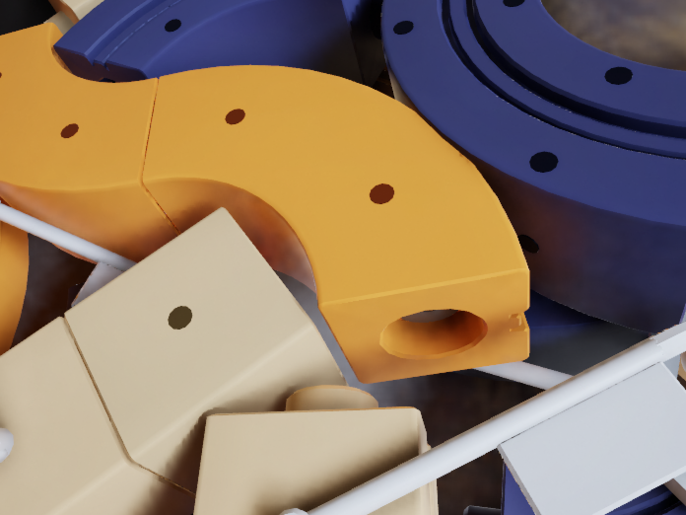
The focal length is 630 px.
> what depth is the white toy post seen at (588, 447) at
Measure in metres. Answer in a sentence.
I'd say 0.081 metres.
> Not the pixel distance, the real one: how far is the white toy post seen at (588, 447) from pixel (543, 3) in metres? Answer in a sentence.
I'd say 0.112 metres.
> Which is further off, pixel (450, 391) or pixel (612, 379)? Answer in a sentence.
I'd go with pixel (450, 391).
